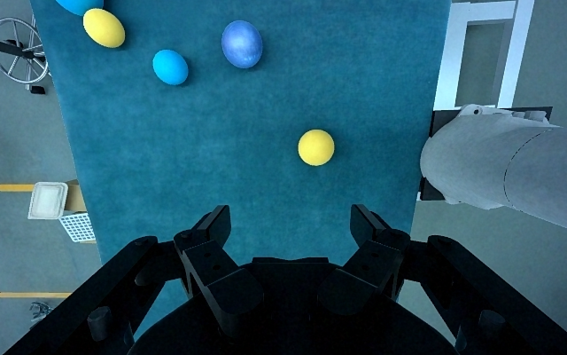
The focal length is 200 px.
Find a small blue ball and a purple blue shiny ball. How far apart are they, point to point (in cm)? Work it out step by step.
Small blue ball: at (174, 66), depth: about 31.7 cm
Purple blue shiny ball: at (248, 48), depth: about 29.8 cm
Gap in the image plane: about 11.8 cm
Depth gap = 31.7 - 29.8 = 1.9 cm
Distance = sqrt(gap in the image plane^2 + depth gap^2) = sqrt(11.8^2 + 1.9^2) = 12.0 cm
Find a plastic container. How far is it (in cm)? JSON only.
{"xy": [53, 194], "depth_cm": 86.9}
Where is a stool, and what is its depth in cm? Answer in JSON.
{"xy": [29, 53], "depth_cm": 89.1}
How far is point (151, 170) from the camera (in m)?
0.40
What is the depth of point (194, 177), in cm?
40.6
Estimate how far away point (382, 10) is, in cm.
33.2
